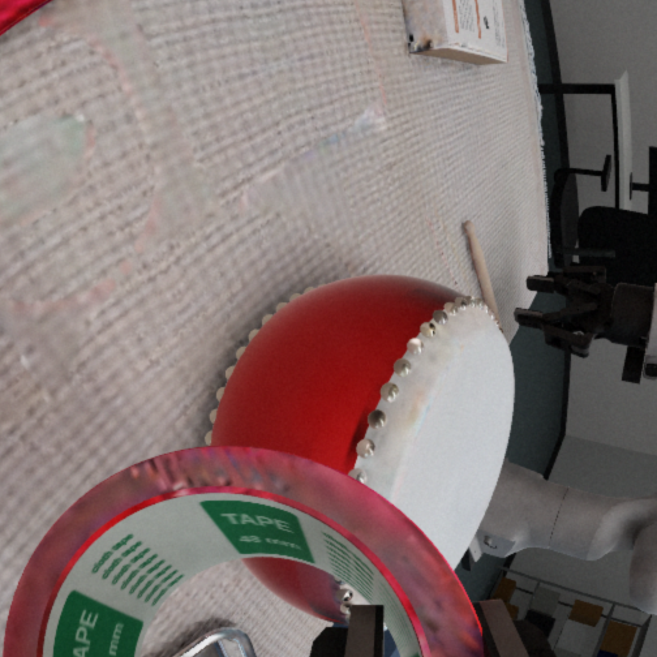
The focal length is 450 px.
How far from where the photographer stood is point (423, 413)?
0.200m

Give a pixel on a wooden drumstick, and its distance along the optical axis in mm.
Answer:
(477,260), 528 mm

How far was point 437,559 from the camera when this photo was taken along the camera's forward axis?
0.079m

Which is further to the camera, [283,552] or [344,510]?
[283,552]

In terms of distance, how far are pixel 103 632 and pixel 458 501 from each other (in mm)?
227

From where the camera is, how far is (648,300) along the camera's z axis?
417 mm

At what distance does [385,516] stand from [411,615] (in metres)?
0.022

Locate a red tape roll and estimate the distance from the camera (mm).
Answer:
(73,578), 80 mm

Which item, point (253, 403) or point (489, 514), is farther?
point (489, 514)

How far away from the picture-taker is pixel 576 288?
0.501 meters

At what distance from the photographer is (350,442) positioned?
0.638 ft

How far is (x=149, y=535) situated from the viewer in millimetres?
98

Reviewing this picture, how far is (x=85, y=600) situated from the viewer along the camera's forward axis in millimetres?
84

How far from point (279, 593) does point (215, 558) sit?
135mm

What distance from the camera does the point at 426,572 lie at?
0.077m

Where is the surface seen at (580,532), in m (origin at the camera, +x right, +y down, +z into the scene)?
(0.375, 0.309, 0.559)

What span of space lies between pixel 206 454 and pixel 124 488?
0.86 inches

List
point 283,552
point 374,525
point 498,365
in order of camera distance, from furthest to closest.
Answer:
point 498,365
point 283,552
point 374,525

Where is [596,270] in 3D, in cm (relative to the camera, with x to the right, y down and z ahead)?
(34.1, -7.9, 50.7)
